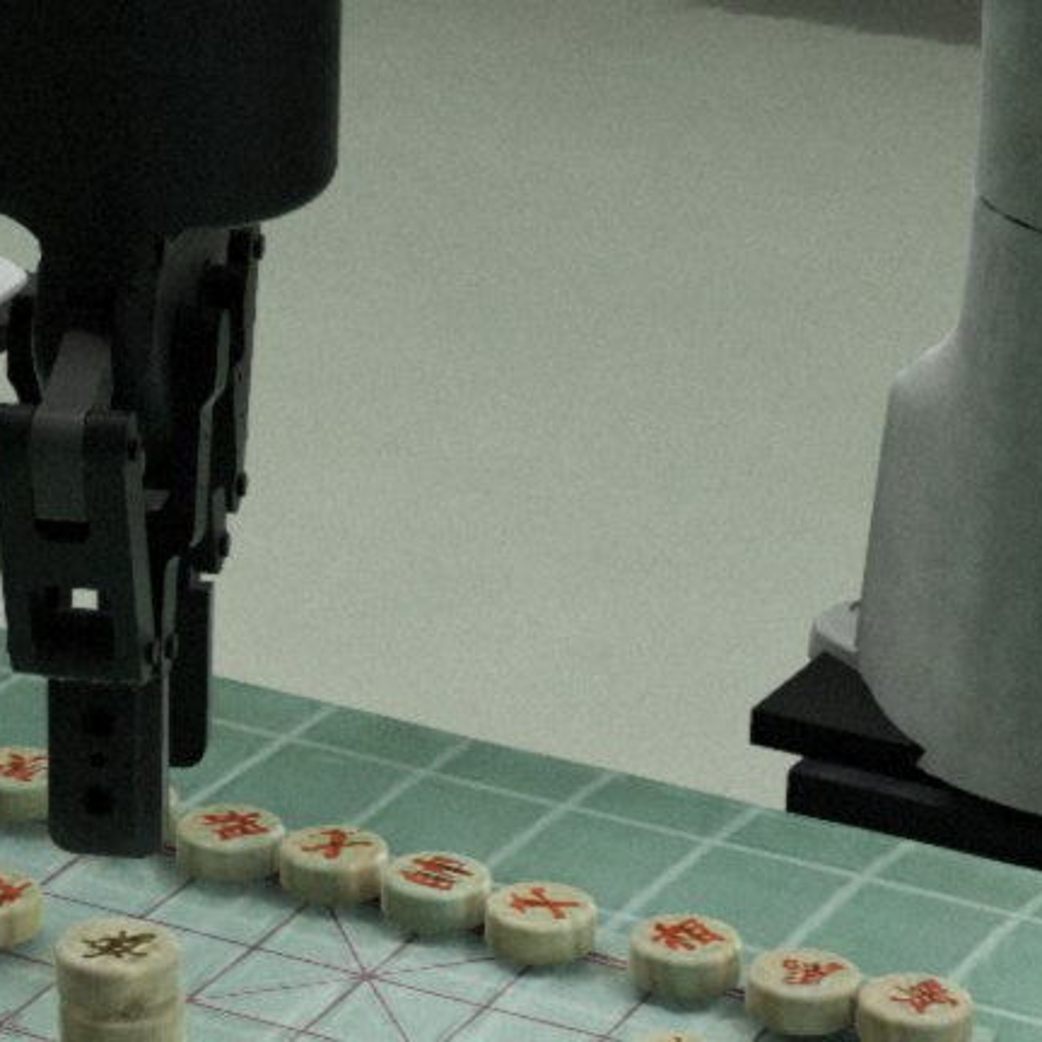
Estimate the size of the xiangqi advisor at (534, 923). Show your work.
Actual size: about 2.5 cm
Endpoints: (484, 923), (595, 923)
Size in the image = 595 - 484 = 111 px
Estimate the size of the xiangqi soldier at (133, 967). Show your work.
Actual size: about 2.5 cm
Endpoints: (55, 967), (180, 967)
Size in the image = 180 - 55 = 125 px
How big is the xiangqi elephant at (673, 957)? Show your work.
Actual size: about 2.5 cm
Endpoints: (627, 957), (742, 957)
Size in the image = 742 - 627 = 115 px
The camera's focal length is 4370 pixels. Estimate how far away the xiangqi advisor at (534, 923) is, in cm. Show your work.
Depth = focal length * actual size / size in the image = 4370 * 2.5 / 111 = 98.4 cm
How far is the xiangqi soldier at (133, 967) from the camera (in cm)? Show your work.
Depth = focal length * actual size / size in the image = 4370 * 2.5 / 125 = 87.4 cm
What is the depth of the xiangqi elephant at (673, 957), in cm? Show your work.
Depth = focal length * actual size / size in the image = 4370 * 2.5 / 115 = 95.0 cm
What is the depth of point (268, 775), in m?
1.074
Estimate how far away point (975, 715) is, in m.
1.071
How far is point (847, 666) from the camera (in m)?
1.132
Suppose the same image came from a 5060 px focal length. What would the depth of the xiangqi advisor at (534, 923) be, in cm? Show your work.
Depth = focal length * actual size / size in the image = 5060 * 2.5 / 111 = 114.0 cm
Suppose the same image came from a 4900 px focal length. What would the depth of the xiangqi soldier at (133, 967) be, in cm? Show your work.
Depth = focal length * actual size / size in the image = 4900 * 2.5 / 125 = 98.0 cm
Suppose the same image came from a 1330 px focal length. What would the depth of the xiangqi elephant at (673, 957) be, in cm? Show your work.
Depth = focal length * actual size / size in the image = 1330 * 2.5 / 115 = 28.9 cm
